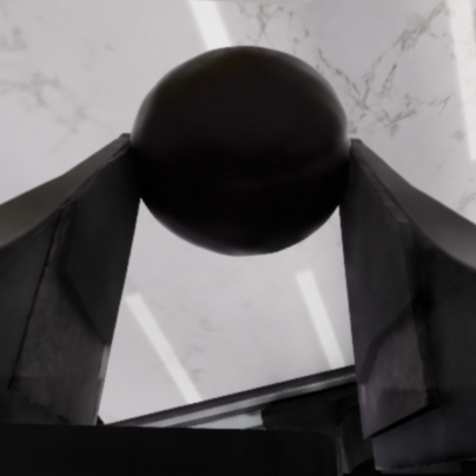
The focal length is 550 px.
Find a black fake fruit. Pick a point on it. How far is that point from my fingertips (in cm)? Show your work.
Where the fingertips would meet: at (240, 132), depth ≈ 14.5 cm
Black fake fruit: at (226, 158), depth ≈ 12.2 cm
Ahead = object depth - fingertip depth = 12.2 - 14.5 = -2.3 cm
Right of the fingertips ≈ -0.2 cm
Down from the fingertips ≈ 0.7 cm
Distance = √(ahead² + right² + down²) = √((-2.3)² + (-0.2)² + 0.7²) = 2.4 cm
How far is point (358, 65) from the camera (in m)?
0.367
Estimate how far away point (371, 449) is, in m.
0.462
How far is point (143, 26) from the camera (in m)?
0.350
